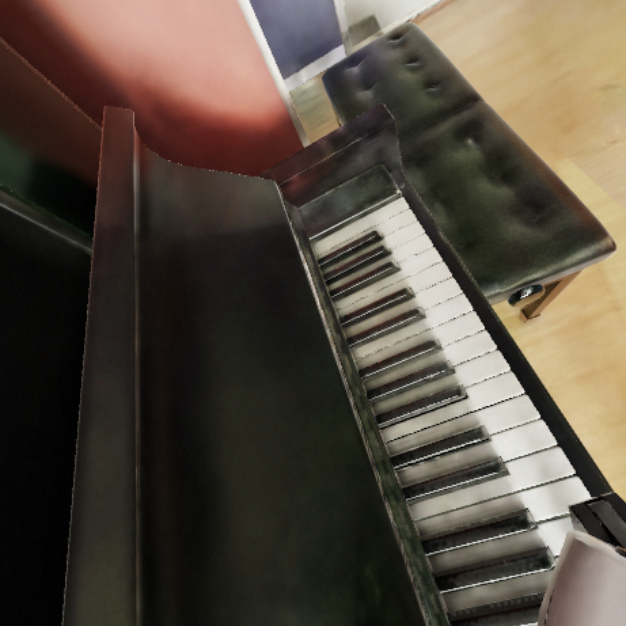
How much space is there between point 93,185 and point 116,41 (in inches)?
10.52

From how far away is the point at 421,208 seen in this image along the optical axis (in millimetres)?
408

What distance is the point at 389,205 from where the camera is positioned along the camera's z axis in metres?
0.409

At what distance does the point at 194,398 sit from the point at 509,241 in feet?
2.104

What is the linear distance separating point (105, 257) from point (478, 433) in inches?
13.22

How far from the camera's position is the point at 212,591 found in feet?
0.556

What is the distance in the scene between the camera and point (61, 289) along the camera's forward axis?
0.782ft

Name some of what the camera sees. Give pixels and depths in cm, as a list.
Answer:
- piano keyboard lid (247, 456): 21.4 cm

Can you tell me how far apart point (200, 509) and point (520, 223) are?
713mm

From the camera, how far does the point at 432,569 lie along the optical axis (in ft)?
0.842

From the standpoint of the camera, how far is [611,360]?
2.749 ft

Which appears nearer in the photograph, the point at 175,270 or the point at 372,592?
the point at 372,592

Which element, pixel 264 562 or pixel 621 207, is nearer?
pixel 264 562

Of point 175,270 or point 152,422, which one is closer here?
point 152,422

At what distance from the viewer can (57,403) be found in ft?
0.663

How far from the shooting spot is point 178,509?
0.588 ft

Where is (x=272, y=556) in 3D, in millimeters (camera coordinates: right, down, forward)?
(-25, 153, 189)

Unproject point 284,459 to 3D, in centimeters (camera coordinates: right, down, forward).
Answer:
(-2.0, 10.8, 22.1)
